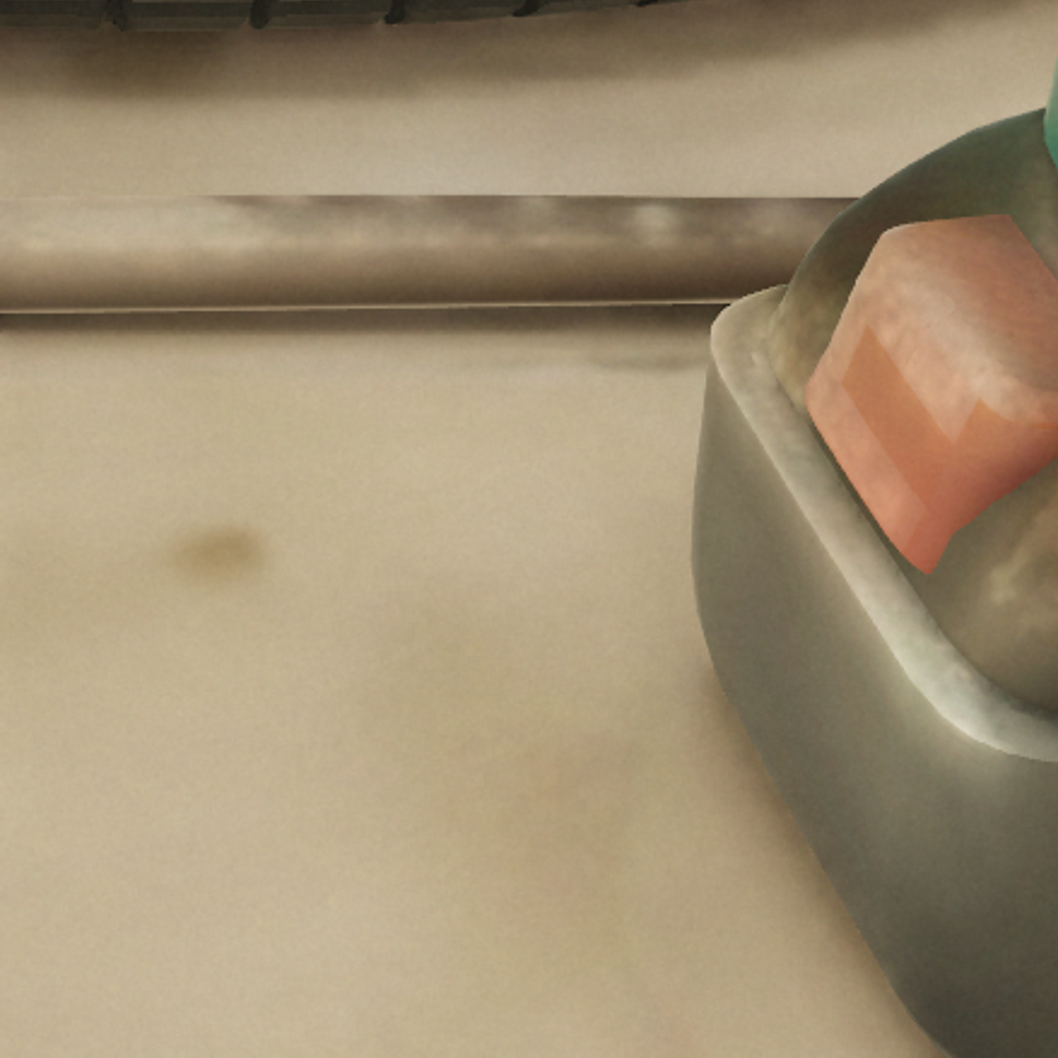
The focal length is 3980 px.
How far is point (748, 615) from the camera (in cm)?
35.1
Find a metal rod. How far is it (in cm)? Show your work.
Position in the image: (319, 259)
Opposite edges: (428, 195), (428, 308)
Size in pixels = 308 - 195 = 113 px
True size: about 1.2 cm
Distance from the camera = focal length * true size / size in pixels = 3980 * 1.2 / 113 = 42.3 cm
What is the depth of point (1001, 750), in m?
0.313
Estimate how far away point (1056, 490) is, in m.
0.317
